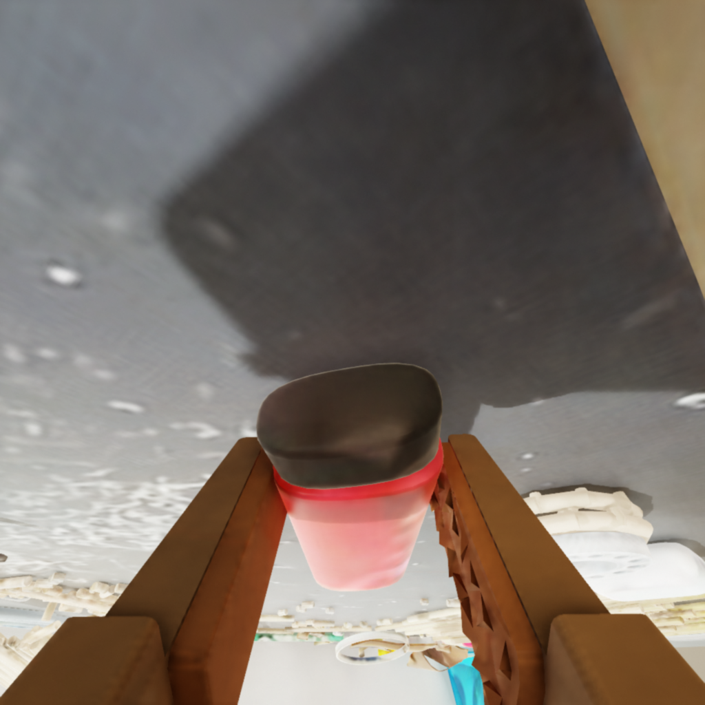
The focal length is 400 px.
Camera distance of the red container seen at column 362, row 527? -> 6 cm
Camera-to-point at column 204, row 344 range? -> 7 cm
Calculate the distance from the red container seen at column 362, row 527 to the point at column 533, row 418. -> 5 cm
Of the two, the point at column 533, row 418 and the point at column 635, row 341, which one is farther back? -> the point at column 533, row 418
Could you tell me how far apart the point at column 359, row 485 and the point at column 635, row 341 really are? -> 6 cm
What's the distance to the point at column 375, row 224 from the camera position? -> 5 cm
